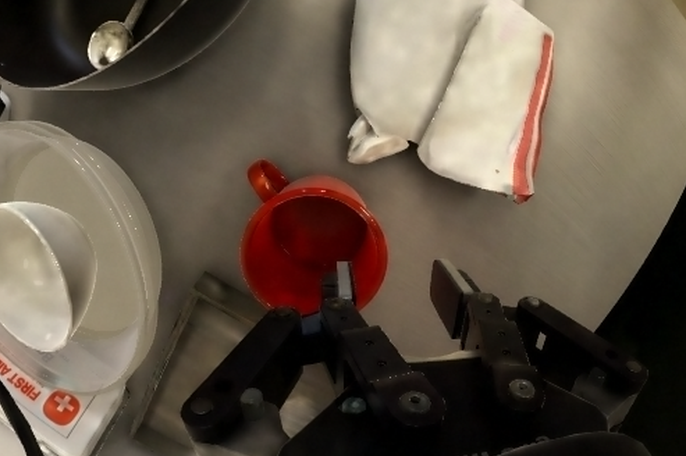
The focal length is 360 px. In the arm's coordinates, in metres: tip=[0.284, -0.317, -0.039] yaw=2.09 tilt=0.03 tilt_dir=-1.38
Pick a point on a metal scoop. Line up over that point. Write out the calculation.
Metal scoop: pixel (112, 36)
Where the gripper would land: (381, 246)
Error right in the picture ≈ -0.214 m
Error up in the picture ≈ 0.158 m
Picture right, in the arm's axes = (cos(yaw), sin(yaw)) = (cos(2.09), sin(2.09)) = (-0.496, 0.868)
Picture up, in the arm's axes = (-sin(yaw), cos(yaw)) = (-0.868, -0.496)
Move = error right * picture right + error up * picture up = -0.214 * (-0.496, 0.868) + 0.158 * (-0.868, -0.496) = (-0.031, -0.264) m
Target = tip + move = (0.284, -0.317) + (-0.031, -0.264) = (0.253, -0.581) m
Length of the move = sqrt((-0.031)^2 + (-0.264)^2) = 0.266 m
Lined up to begin with (within 0.02 m)? 0.266 >= 0.02, so no
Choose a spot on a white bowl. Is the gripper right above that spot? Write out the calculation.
White bowl: pixel (27, 255)
Where the gripper would land: (381, 246)
Error right in the picture ≈ -0.325 m
Error up in the picture ≈ -0.029 m
Picture right, in the arm's axes = (cos(yaw), sin(yaw)) = (cos(2.09), sin(2.09)) = (-0.496, 0.868)
Picture up, in the arm's axes = (-sin(yaw), cos(yaw)) = (-0.868, -0.496)
Move = error right * picture right + error up * picture up = -0.325 * (-0.496, 0.868) + (-0.029) * (-0.868, -0.496) = (0.186, -0.268) m
Target = tip + move = (0.284, -0.317) + (0.186, -0.268) = (0.470, -0.585) m
Length of the move = sqrt(0.186^2 + (-0.268)^2) = 0.326 m
Lined up (within 0.02 m)? 0.326 >= 0.02, so no
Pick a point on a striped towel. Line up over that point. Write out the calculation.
Striped towel: pixel (462, 50)
Where the gripper would land: (381, 246)
Error right in the picture ≈ 0.065 m
Error up in the picture ≈ 0.128 m
Picture right, in the arm's axes = (cos(yaw), sin(yaw)) = (cos(2.09), sin(2.09)) = (-0.496, 0.868)
Picture up, in the arm's axes = (-sin(yaw), cos(yaw)) = (-0.868, -0.496)
Move = error right * picture right + error up * picture up = 0.065 * (-0.496, 0.868) + 0.128 * (-0.868, -0.496) = (-0.143, -0.007) m
Target = tip + move = (0.284, -0.317) + (-0.143, -0.007) = (0.141, -0.324) m
Length of the move = sqrt((-0.143)^2 + (-0.007)^2) = 0.143 m
Lined up to begin with (within 0.02 m)? 0.143 >= 0.02, so no
